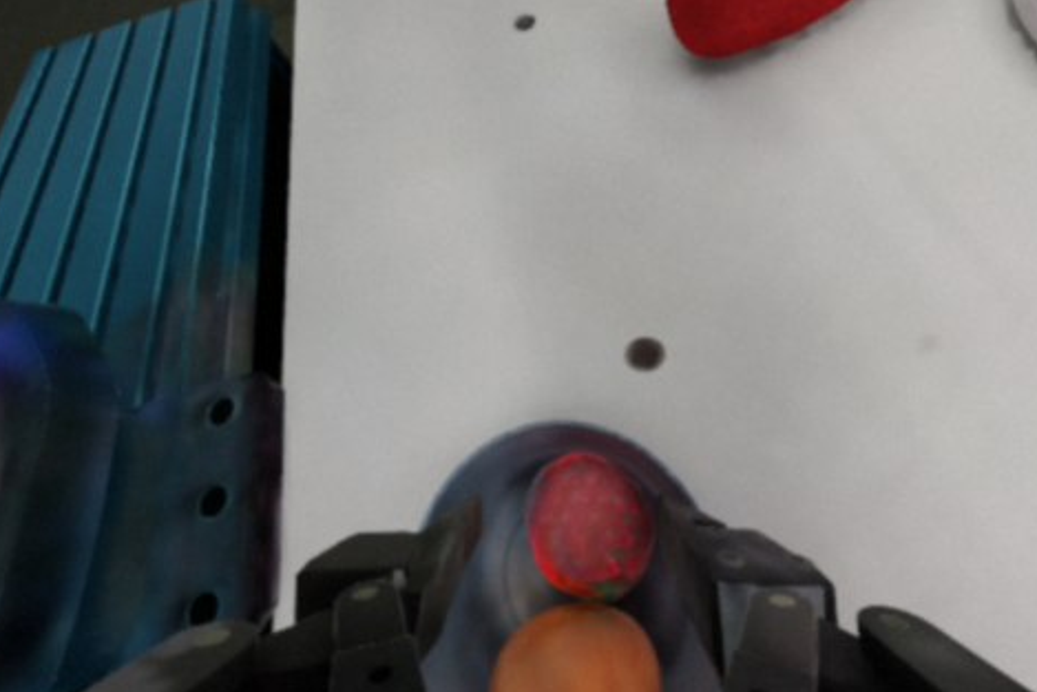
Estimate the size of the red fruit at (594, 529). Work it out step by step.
Physical size ~ 5.3 cm
Endpoints: (526, 495), (649, 557)
Size in the image = sqrt((649 - 526)**2 + (557 - 495)**2) = 138 px
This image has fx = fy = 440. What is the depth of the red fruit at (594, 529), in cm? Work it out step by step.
Distance = focal length * physical size / size in the image = 440 * 5.3 / 138 = 16.9 cm
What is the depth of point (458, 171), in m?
0.310
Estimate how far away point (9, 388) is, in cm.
17.3
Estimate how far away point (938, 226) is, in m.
0.241
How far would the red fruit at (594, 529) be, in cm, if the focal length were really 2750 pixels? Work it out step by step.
Distance = focal length * physical size / size in the image = 2750 * 5.3 / 138 = 105.6 cm
